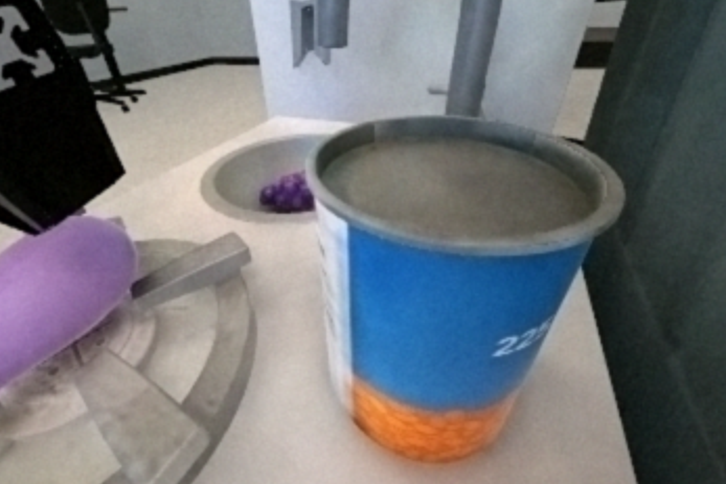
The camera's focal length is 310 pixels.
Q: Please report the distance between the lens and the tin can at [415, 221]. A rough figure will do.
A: 6 centimetres
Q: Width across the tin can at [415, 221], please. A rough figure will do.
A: 6 centimetres
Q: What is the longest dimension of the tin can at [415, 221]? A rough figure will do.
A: 10 centimetres
